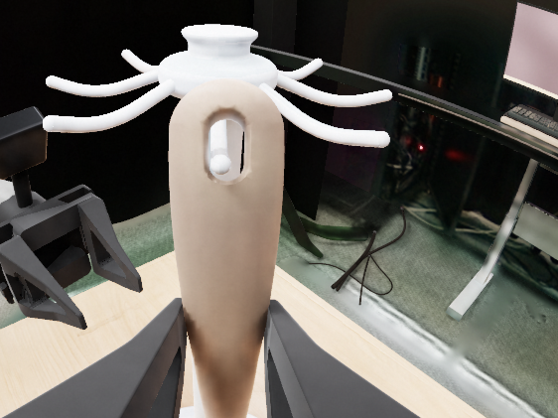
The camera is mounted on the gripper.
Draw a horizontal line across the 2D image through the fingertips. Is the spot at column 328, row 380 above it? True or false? false
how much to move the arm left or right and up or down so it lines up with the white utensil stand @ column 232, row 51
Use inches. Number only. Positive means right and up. (0.1, 2.8)
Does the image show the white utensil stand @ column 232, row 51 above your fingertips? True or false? true
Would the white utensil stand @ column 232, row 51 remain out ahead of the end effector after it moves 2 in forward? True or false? false
